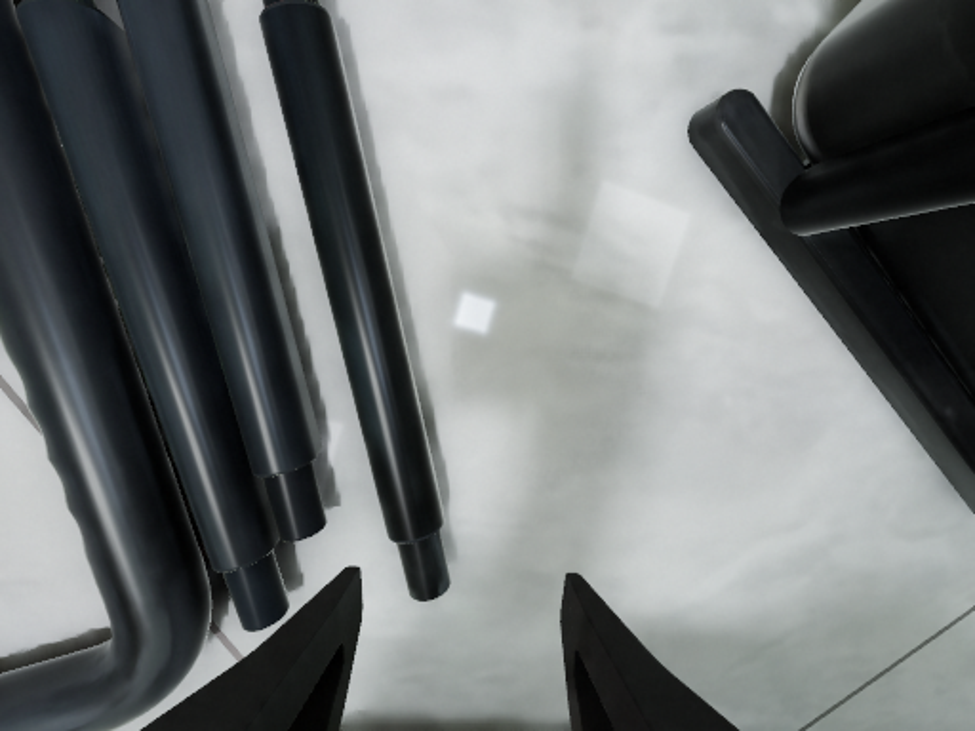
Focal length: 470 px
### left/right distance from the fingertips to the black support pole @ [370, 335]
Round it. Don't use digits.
Left: four centimetres

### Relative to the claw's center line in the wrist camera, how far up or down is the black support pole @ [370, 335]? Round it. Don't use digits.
Up: three centimetres

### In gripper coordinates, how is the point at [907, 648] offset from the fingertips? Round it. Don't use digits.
Right: twenty-nine centimetres, down: twenty centimetres, forward: fifteen centimetres

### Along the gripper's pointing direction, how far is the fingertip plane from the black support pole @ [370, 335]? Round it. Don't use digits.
Eleven centimetres

